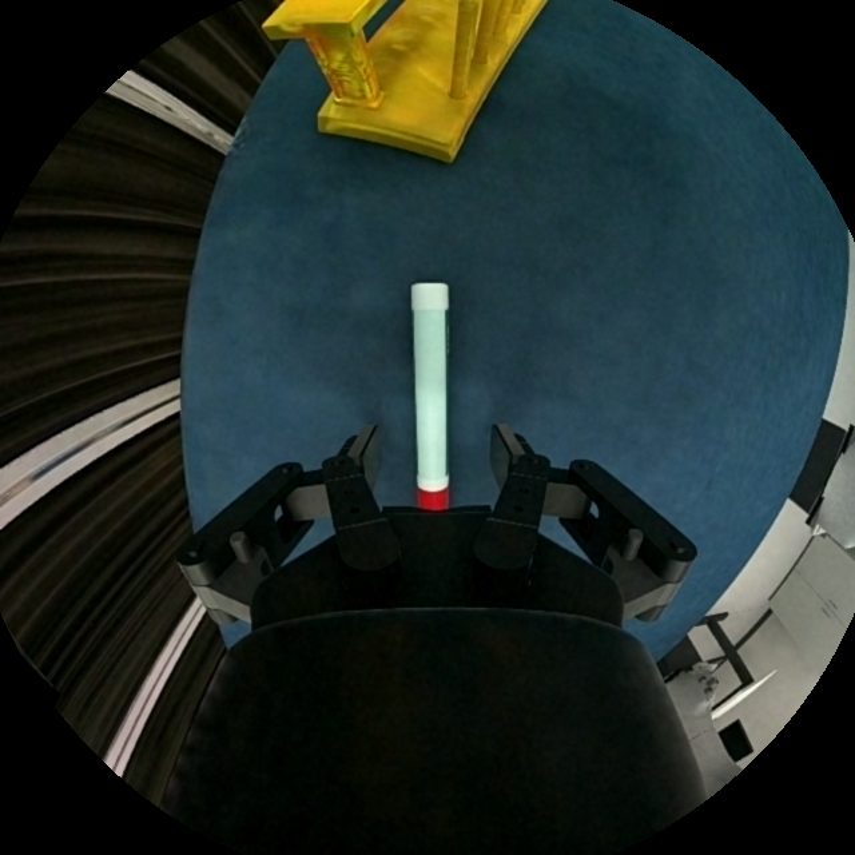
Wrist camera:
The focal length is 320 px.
Prompt: What's the z-distance of pixel (473,354) from the camera?
Response: 15.9 centimetres or so.

Prompt: How far would the fingers have to move in a straight line to touch pixel (647,278)?
Response: roughly 15.4 centimetres

Prompt: Along the approach vector, what's the offset from the TCP to pixel (277,191)?
Response: 2.1 centimetres from the fingertips.

